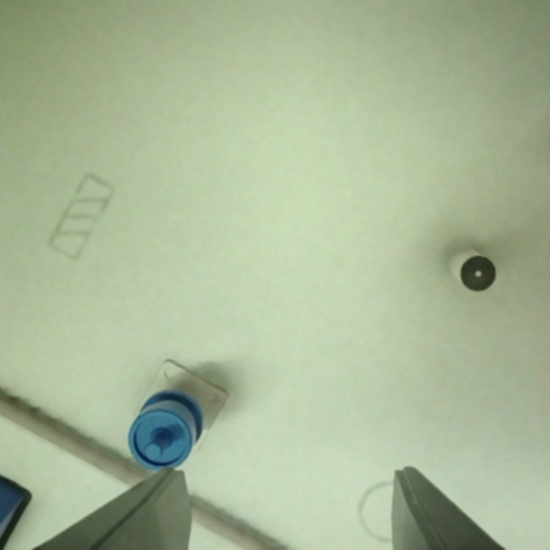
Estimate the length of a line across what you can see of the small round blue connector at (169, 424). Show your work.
Real size ~ 1.9 cm
Endpoints: (146, 467), (186, 393)
Size in pixels = sqrt((186 - 146)**2 + (467 - 393)**2) = 84 px
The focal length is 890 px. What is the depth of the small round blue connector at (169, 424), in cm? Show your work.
Depth = focal length * real size / size in pixels = 890 * 1.9 / 84 = 20.1 cm
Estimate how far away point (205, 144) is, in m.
0.207
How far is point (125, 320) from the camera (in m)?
0.212
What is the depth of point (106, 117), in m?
0.206
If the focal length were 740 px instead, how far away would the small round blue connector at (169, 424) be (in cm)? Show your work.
Depth = focal length * real size / size in pixels = 740 * 1.9 / 84 = 16.7 cm
